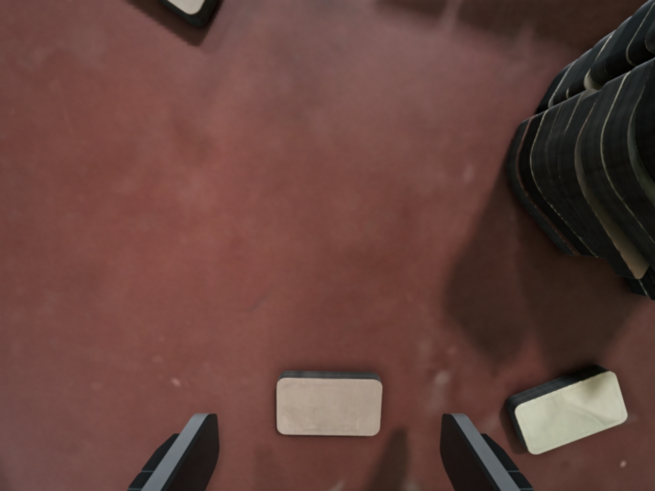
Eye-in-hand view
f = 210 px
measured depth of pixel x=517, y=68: 82 millimeters
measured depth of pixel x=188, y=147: 85 millimeters
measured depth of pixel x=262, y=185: 87 millimeters
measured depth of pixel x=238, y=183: 87 millimeters
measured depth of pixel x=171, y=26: 79 millimeters
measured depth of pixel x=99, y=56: 81 millimeters
